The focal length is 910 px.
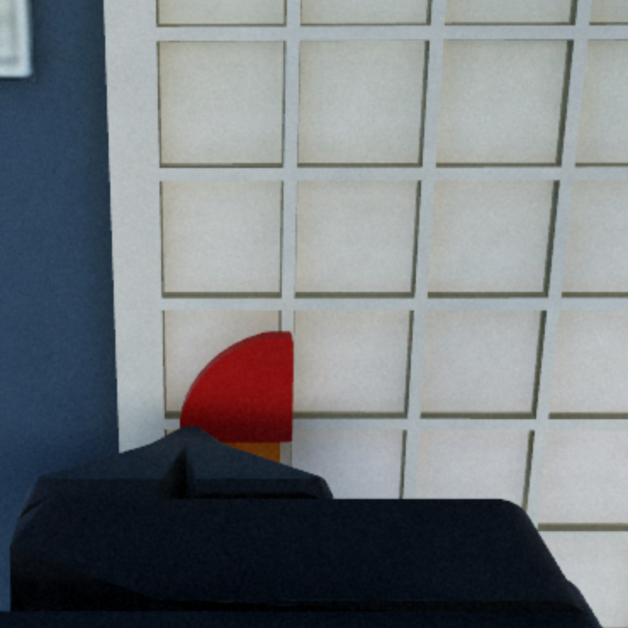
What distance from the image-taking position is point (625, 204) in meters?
0.202

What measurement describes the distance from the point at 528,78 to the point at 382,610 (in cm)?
12.1

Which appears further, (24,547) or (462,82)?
(462,82)

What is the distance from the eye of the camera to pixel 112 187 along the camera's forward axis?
187 millimetres

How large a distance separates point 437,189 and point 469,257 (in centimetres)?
1.7

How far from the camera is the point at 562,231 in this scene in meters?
0.200

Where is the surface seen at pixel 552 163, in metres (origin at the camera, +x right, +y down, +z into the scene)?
(0.050, -0.032, 0.197)

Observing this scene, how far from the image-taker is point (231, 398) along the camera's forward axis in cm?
20.2

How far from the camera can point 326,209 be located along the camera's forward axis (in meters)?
0.196

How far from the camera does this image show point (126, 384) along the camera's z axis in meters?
0.203

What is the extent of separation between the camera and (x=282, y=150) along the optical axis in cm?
19.0

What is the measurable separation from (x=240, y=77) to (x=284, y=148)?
0.68 inches

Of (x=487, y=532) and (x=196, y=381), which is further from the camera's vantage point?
(x=196, y=381)

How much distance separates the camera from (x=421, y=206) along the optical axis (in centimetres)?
19.5

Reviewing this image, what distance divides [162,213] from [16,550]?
92 millimetres

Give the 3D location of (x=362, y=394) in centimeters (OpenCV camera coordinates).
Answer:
(1.1, 1.8, 21.2)

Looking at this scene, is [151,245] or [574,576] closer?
[151,245]
